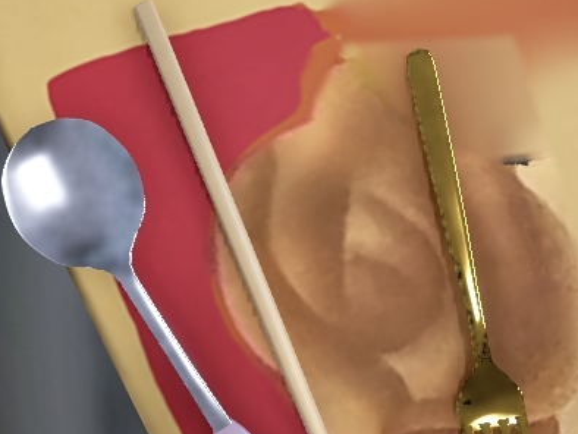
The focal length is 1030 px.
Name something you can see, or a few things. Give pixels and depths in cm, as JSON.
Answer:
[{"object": "gold fork", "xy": [486, 401], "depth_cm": 32.3}, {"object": "silver spoon", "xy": [72, 179], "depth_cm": 31.8}, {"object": "wooden chopstick", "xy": [145, 18], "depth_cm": 31.3}]

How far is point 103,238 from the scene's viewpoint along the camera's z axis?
1.039 feet

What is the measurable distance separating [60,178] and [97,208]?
1.5cm

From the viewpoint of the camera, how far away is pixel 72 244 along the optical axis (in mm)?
316

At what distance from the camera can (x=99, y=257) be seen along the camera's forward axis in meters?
0.315

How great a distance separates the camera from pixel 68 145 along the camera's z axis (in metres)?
0.317

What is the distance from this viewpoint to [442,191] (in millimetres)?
319

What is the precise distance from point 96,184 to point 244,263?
53 mm

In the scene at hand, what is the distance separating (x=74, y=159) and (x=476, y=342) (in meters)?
0.136

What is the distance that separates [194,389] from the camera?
313 mm

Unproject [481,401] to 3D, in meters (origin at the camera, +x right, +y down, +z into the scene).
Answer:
(0.059, 0.057, 0.322)

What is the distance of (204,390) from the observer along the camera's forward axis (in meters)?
0.314

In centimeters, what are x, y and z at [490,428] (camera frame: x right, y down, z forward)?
(6.2, 6.5, 32.2)

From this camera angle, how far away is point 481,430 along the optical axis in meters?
0.322

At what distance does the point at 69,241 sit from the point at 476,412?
0.137 m
